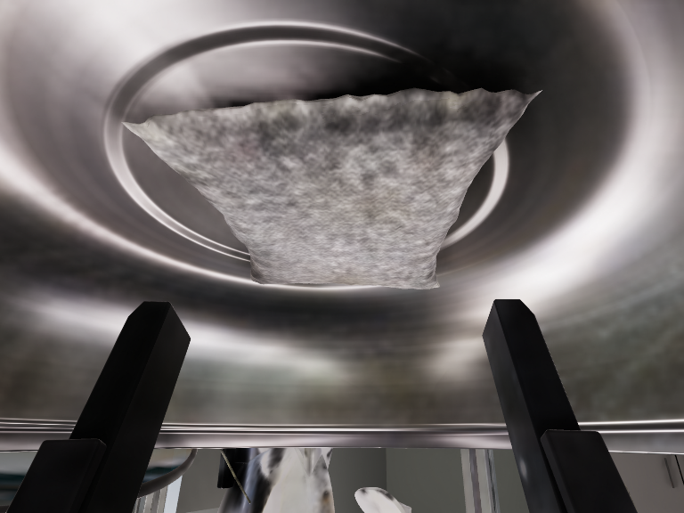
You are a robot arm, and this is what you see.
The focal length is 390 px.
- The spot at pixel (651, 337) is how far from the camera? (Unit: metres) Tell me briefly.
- Estimated at 0.137 meters.
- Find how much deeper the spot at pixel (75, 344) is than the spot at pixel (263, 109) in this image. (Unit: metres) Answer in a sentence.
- The spot at pixel (75, 344) is 0.093 meters farther back.
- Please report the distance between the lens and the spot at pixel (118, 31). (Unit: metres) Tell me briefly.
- 0.083 meters or so.
